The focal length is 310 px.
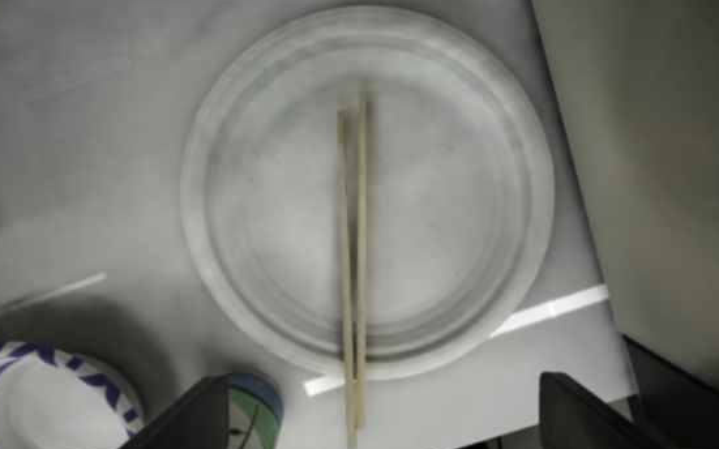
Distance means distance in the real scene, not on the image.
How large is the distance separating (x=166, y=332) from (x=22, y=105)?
0.173 m

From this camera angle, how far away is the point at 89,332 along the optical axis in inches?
9.33

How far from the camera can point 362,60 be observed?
192 millimetres

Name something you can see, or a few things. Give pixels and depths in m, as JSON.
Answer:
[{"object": "wooden chopstick", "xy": [360, 308], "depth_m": 0.197}, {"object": "wooden chopsticks", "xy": [341, 115], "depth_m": 0.201}]

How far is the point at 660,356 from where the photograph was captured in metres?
0.172

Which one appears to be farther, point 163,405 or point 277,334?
point 163,405

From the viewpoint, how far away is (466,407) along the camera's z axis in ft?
0.736

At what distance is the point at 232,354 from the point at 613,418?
0.231 meters

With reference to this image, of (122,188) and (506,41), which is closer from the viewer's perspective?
(506,41)

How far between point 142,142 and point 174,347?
0.472 ft

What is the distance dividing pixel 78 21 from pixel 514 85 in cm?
26.7

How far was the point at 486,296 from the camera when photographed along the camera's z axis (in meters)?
0.196

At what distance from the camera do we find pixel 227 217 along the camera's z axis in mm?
207

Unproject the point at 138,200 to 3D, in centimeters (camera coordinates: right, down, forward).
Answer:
(-14.7, -1.5, 22.3)

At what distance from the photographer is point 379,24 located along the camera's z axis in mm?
177

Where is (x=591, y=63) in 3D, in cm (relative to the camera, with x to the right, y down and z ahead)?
(11.7, -8.0, 15.4)

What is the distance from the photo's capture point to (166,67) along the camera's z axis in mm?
212

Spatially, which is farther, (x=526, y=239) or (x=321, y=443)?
(x=321, y=443)
